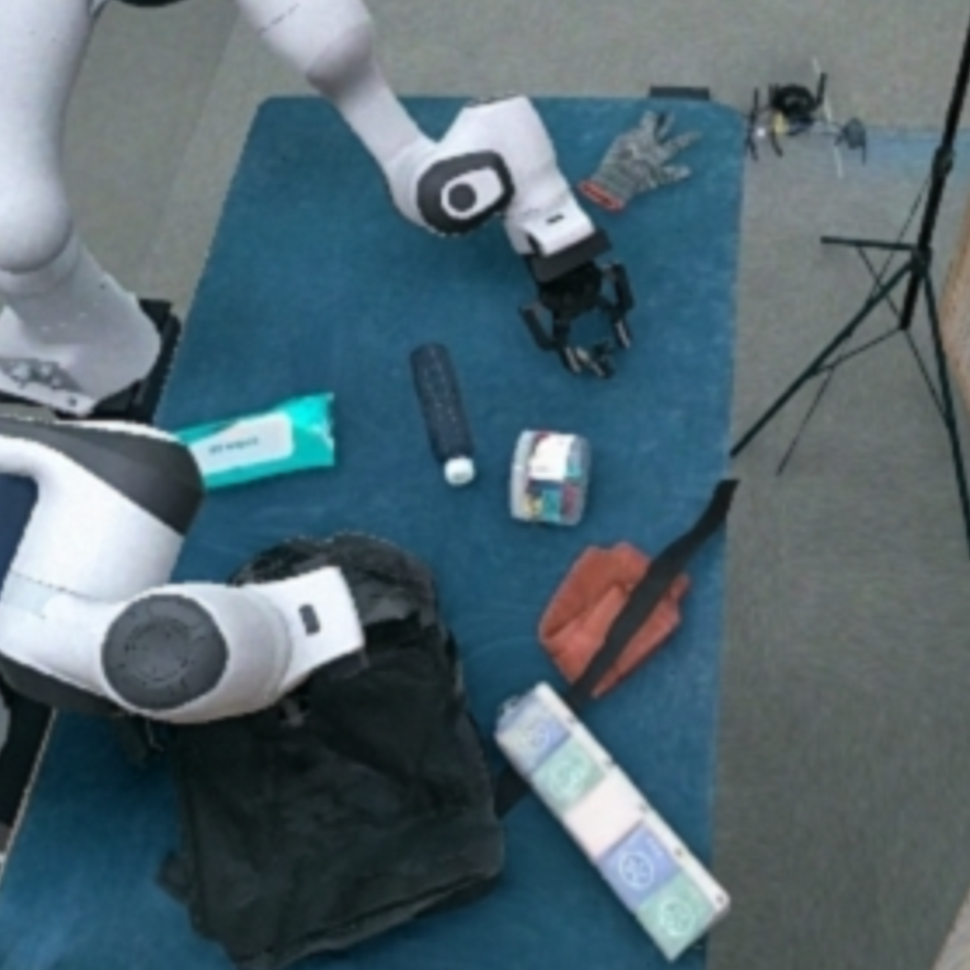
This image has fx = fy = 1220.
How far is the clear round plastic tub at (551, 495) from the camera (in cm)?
134.6
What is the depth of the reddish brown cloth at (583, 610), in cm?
137.0
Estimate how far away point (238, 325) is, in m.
1.605
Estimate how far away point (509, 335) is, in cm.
156.1
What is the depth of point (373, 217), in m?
1.687
